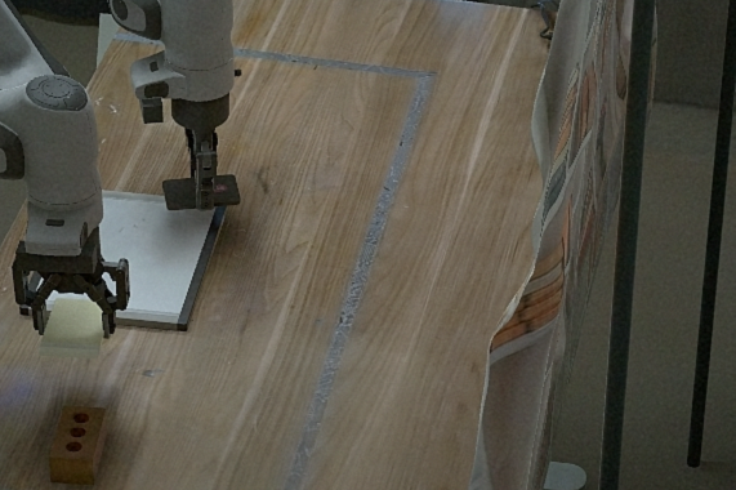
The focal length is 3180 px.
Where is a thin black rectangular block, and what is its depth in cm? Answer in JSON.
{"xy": [183, 200], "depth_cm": 413.8}
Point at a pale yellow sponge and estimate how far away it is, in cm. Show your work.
Location: (72, 330)
Opposite edges: (46, 326), (102, 329)
Span in pixels = √((102 − 46)² + (329 − 326)²) = 56 px
True span ≈ 6.8 cm
Depth = focal length × true span / span in pixels = 3180 × 6.8 / 56 = 386.1 cm
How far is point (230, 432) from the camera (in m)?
3.82
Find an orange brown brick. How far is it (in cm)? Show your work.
Location: (90, 423)
Opposite edges: (54, 439), (102, 451)
Span in pixels = √((102 − 54)² + (451 − 439)²) = 49 px
True span ≈ 6.2 cm
Depth = focal length × true span / span in pixels = 3180 × 6.2 / 49 = 402.4 cm
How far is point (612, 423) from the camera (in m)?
3.47
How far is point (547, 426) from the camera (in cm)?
395.3
